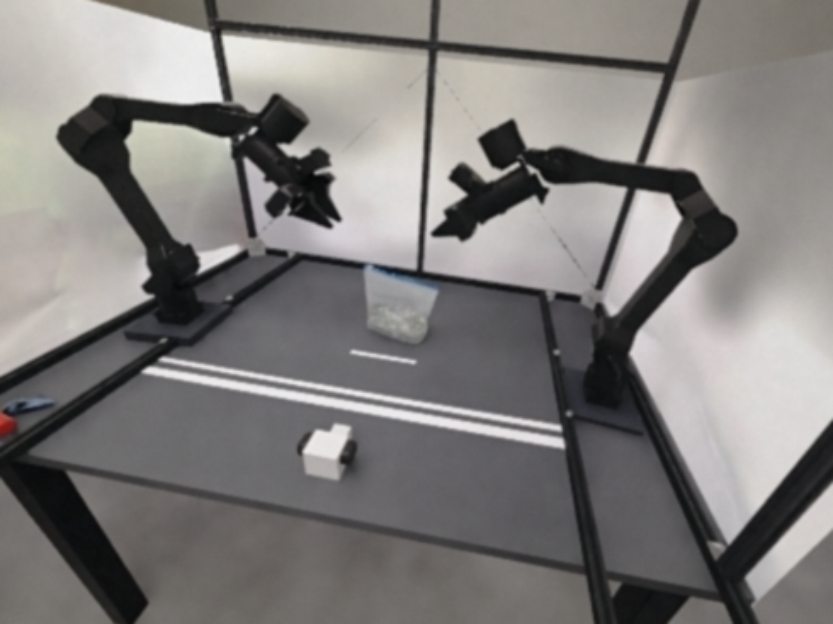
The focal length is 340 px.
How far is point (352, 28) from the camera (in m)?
1.776
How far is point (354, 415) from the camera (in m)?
0.612
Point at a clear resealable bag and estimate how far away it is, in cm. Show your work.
Pixel: (396, 305)
Edge pixels: (367, 297), (428, 316)
Size in pixels = sqrt((428 - 367)^2 + (316 - 297)^2) = 64 px
Real size ≈ 15.9 cm
Distance from the camera = focal length * real size / size in pixels = 340 * 15.9 / 64 = 84.5 cm
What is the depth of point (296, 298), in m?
0.941
